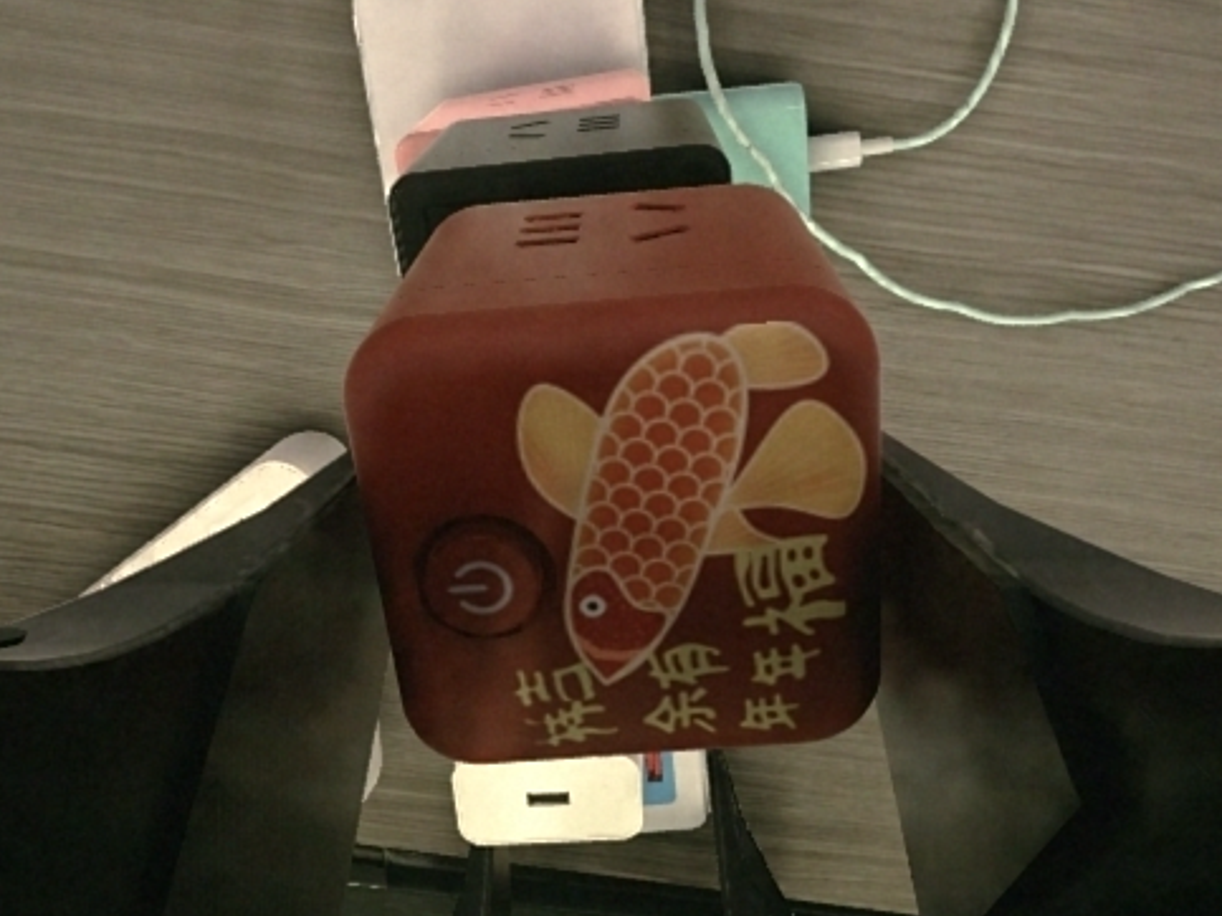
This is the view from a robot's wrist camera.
**The dark red cube adapter at x=689, y=484 or the teal usb charger at x=780, y=102: which one is farther away from the camera?**
teal usb charger

**the dark red cube adapter at x=689, y=484 how wide
(Unit: mm) Number only.**
55

**What is the true 3D distance from the dark red cube adapter at x=689, y=484 to the teal usb charger at x=780, y=102 in mm? Number only.**
204

**What's the z-distance of the long white power strip at x=446, y=21 from the camera in mm? Number only.**
281

